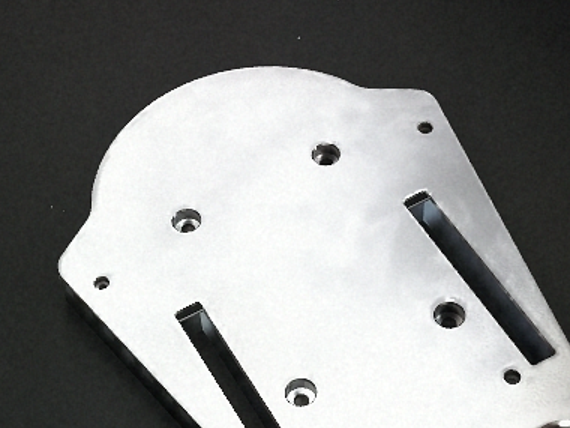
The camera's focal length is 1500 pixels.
Query: Range to the silver metal plate near column 365, row 298?
[A] 1.54 m
[B] 0.40 m
[C] 0.98 m
[D] 0.62 m
Result: [D] 0.62 m
Query: Range to pixel column 251, row 165?
[A] 0.47 m
[B] 0.67 m
Result: [B] 0.67 m
Query: Range to pixel column 269, row 362?
[A] 1.19 m
[B] 0.61 m
Result: [B] 0.61 m
